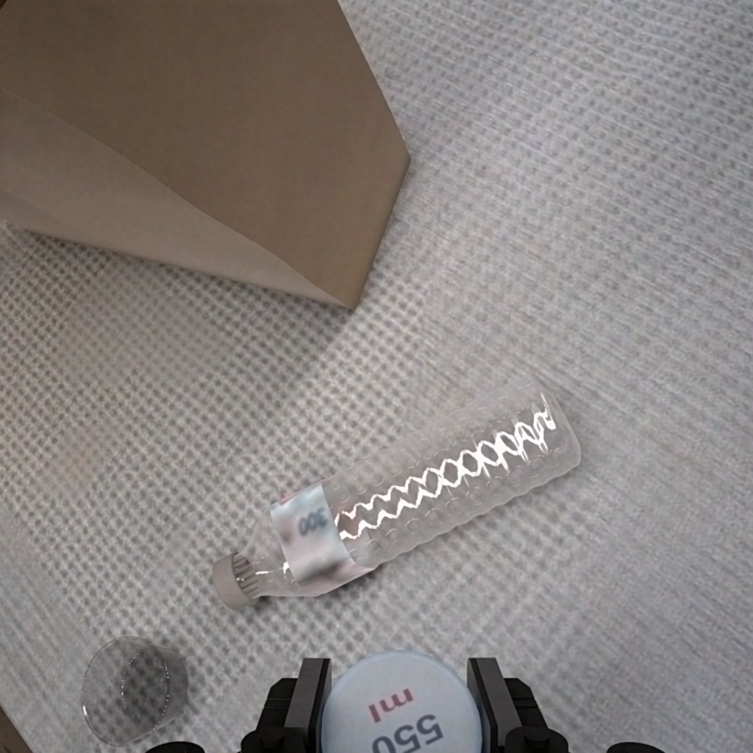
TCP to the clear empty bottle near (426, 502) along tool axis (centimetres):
20
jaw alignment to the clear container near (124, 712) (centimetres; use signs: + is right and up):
[-15, -13]
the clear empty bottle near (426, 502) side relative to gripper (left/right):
right
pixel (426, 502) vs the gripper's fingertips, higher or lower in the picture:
higher
